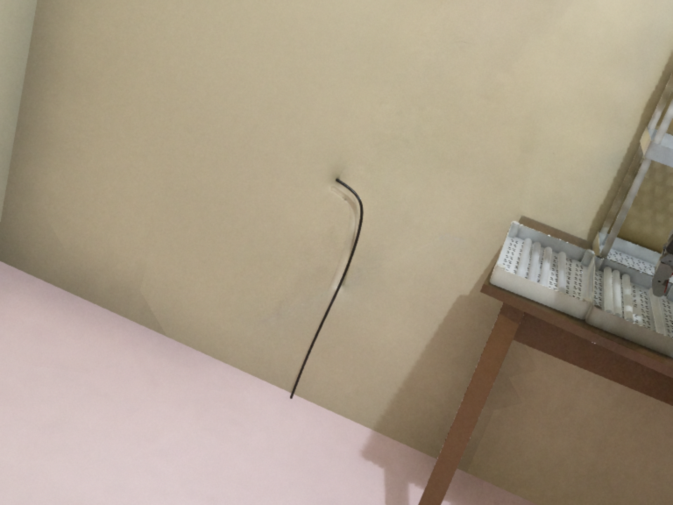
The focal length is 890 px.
Does the camera see point <279, 255> at a greater distance than point <627, 316>?
Options: Yes | No
Yes
Does the camera see point <130, 421> at a greater distance than the tall white shelf rack near <658, 144>?
Options: No | Yes
Yes
Does the camera see point <377, 252> at a greater distance than point <629, 359>?
Options: No | Yes
Yes
Does the camera see point <80, 467> at a greater distance than point <130, 301>?
Options: Yes | No
No
